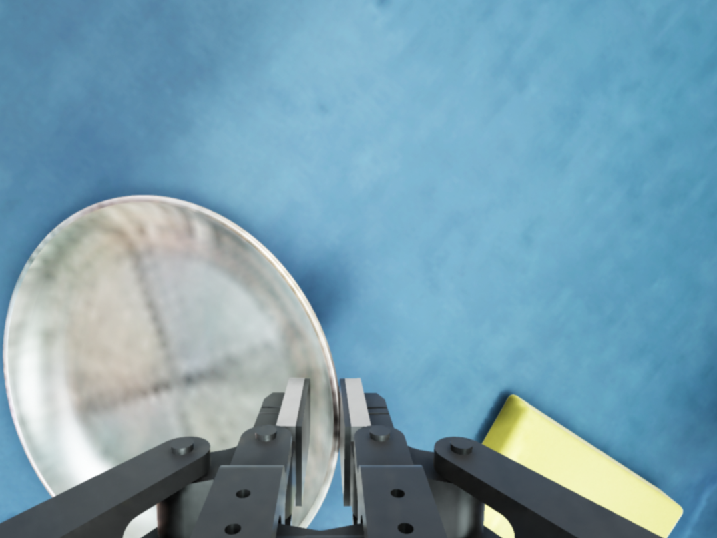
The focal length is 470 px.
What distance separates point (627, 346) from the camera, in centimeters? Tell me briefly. In camera coordinates, point (627, 346) has a depth of 22.8 cm.
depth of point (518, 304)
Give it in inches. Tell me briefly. Point (518, 304) has a depth from the camera of 8.5 in.
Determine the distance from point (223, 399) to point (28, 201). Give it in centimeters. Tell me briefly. The segment joining point (223, 399) and point (28, 201) has a length of 10.8 cm.
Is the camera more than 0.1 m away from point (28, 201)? yes
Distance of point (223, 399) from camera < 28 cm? yes
